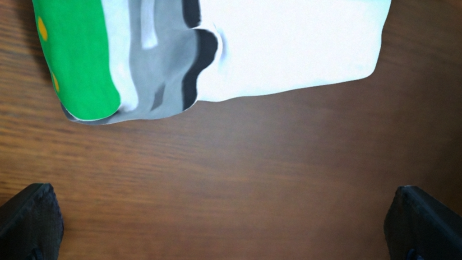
<question>What distance is the surface at (314, 240) from the robot's fingertips? In centimeters, please.</question>
<answer>24.2 centimetres.</answer>
<question>do i go right to grab the surface at (165, 172)? Return a boolean.</question>
<answer>False</answer>
<question>What's the remaining forward stroke to the surface at (165, 172)? In centimeters, please.</question>
<answer>11.0 centimetres.</answer>
<question>i need the depth for the surface at (187, 124)
In centimeters, please.</question>
<answer>23.6 centimetres.</answer>
